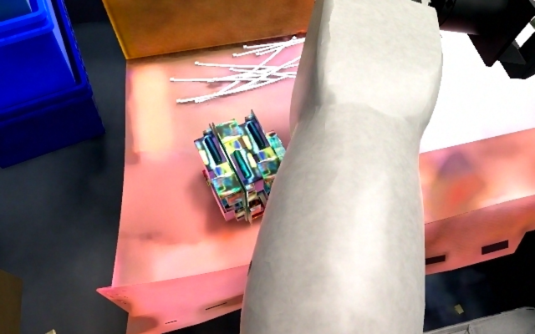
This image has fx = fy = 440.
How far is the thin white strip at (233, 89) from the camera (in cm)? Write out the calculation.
Actual size ≈ 14.8 cm
Endpoints: (176, 102), (280, 79)
Size in pixels = √((280 - 176)² + (102 - 79)²) = 107 px
Depth = focal length · actual size / size in pixels = 440 · 14.8 / 107 = 60.9 cm
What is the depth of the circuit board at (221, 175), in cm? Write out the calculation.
Actual size ≈ 8.1 cm
Endpoints: (202, 136), (235, 203)
Size in pixels = √((235 - 202)² + (203 - 136)²) = 75 px
Depth = focal length · actual size / size in pixels = 440 · 8.1 / 75 = 47.5 cm
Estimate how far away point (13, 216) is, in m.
1.324
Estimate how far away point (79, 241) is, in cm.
129.2
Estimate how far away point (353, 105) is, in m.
0.276
